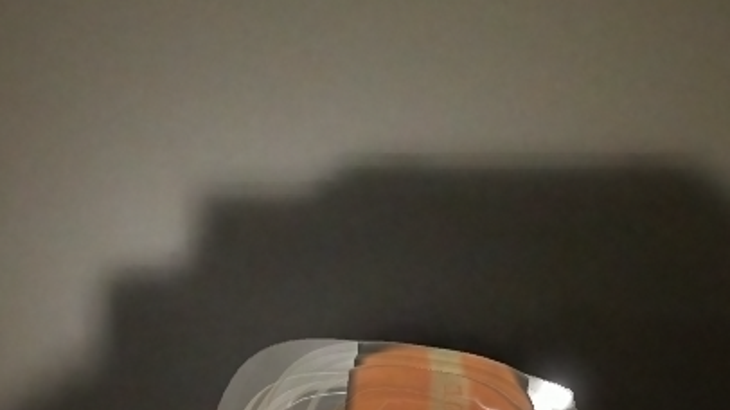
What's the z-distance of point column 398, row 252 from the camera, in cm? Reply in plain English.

In camera coordinates, point column 398, row 252 has a depth of 12.9 cm.

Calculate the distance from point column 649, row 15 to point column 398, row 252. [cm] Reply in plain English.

As the crow flies, point column 649, row 15 to point column 398, row 252 is 3.8 cm.

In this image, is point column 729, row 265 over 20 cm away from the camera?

no

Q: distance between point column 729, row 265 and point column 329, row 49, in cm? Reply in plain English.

The Euclidean distance from point column 729, row 265 to point column 329, row 49 measures 4.9 cm.

